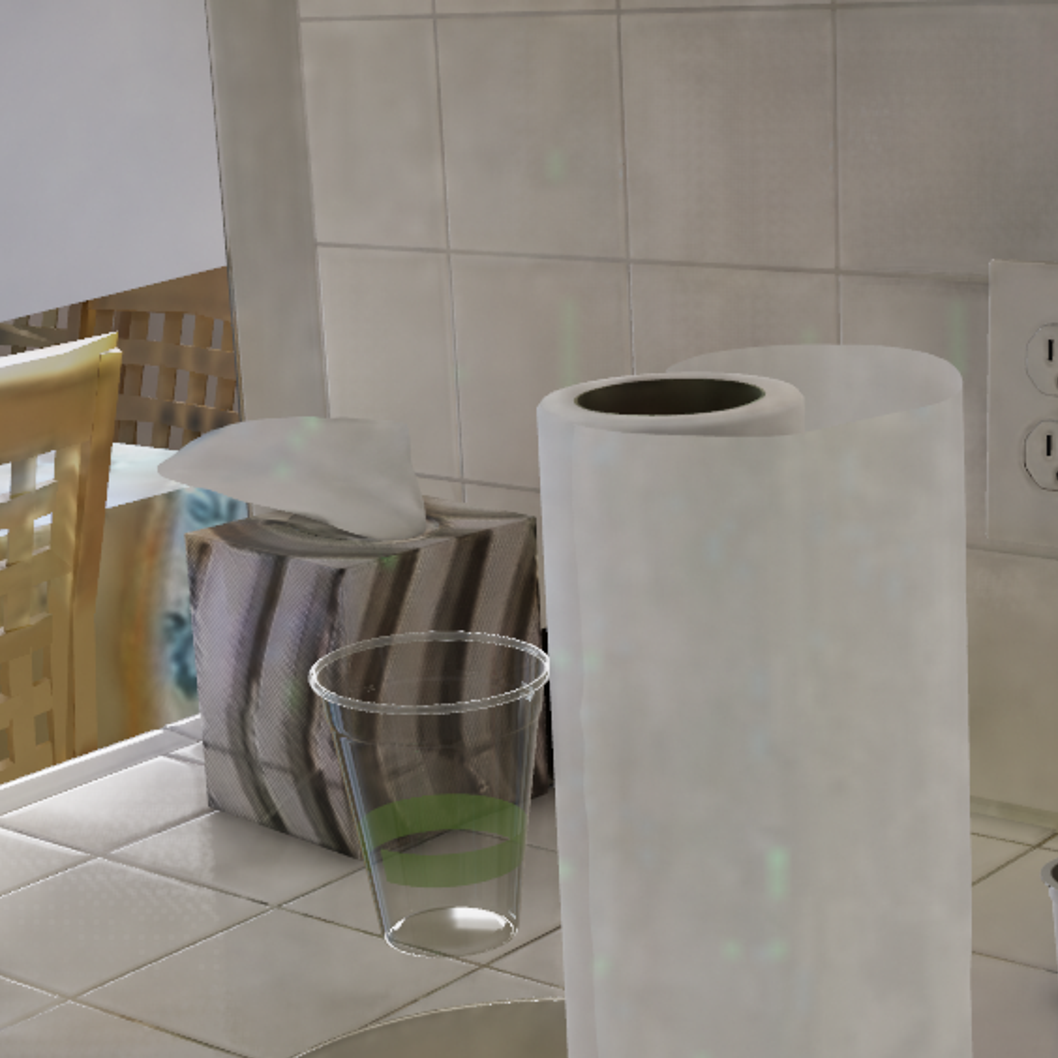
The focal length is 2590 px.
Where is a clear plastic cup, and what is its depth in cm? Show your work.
Position in the image: (462, 745)
Edges: (428, 632), (428, 956)
Size in pixels = 956 - 632 = 324 px
Real size ≈ 13.1 cm
Distance from the camera = focal length × real size / size in pixels = 2590 × 13.1 / 324 = 104.7 cm
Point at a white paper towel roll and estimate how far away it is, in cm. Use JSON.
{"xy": [756, 483], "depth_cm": 54.0}
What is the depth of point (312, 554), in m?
1.097
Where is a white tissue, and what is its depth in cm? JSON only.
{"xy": [302, 479], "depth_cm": 117.1}
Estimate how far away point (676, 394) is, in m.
0.599
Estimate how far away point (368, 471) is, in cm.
116.6
